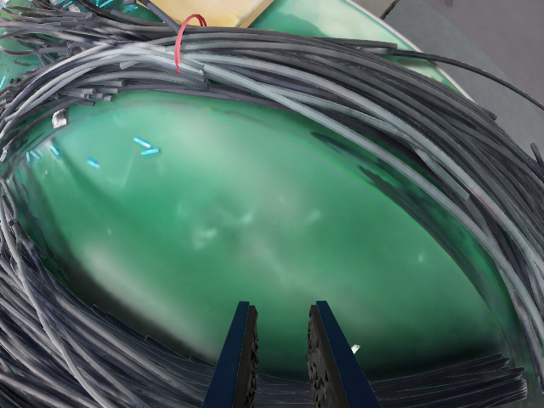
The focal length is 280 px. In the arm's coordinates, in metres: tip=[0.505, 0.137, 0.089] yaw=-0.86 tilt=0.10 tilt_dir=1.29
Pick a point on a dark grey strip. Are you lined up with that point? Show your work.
Dark grey strip: at (163, 14)
Where the gripper would land: (284, 287)
Offset right in the image ≈ -0.060 m
Offset up in the image ≈ 0.143 m
Image right, in the arm's axes = (cos(yaw), sin(yaw)) = (cos(-0.86), sin(-0.86)) = (0.652, -0.758)
Image up, in the arm's axes = (-sin(yaw), cos(yaw)) = (0.758, 0.652)
Move = offset right · image right + offset up · image up = -0.060 · (0.652, -0.758) + 0.143 · (0.758, 0.652) = (0.069, 0.139) m
Target = tip + move = (0.505, 0.137) + (0.069, 0.139) = (0.574, 0.276) m
Length of the move = √(0.069² + 0.139²) = 0.155 m
Lined up (within 0.02 m)? 0.155 ≥ 0.02, so no
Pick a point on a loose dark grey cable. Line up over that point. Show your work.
Loose dark grey cable: at (503, 82)
Where the gripper would land: (284, 287)
Offset right in the image ≈ 0.158 m
Offset up in the image ≈ 0.131 m
Image right, in the arm's axes = (cos(yaw), sin(yaw)) = (cos(-0.86), sin(-0.86)) = (0.652, -0.758)
Image up, in the arm's axes = (-sin(yaw), cos(yaw)) = (0.758, 0.652)
Move = offset right · image right + offset up · image up = 0.158 · (0.652, -0.758) + 0.131 · (0.758, 0.652) = (0.202, -0.034) m
Target = tip + move = (0.505, 0.137) + (0.202, -0.034) = (0.707, 0.103) m
Length of the move = √(0.202² + (-0.034)²) = 0.205 m
Lined up to begin with (within 0.02 m)? 0.205 ≥ 0.02, so no
